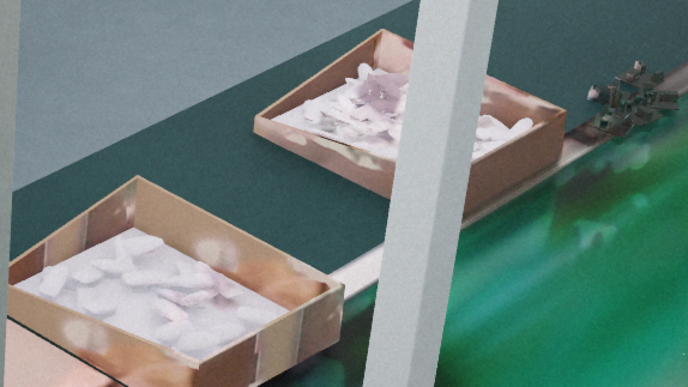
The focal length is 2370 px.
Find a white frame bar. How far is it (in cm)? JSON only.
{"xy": [411, 322], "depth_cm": 166.7}
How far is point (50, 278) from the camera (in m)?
2.389
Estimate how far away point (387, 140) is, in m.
2.758
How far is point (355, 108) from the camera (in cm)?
280.5
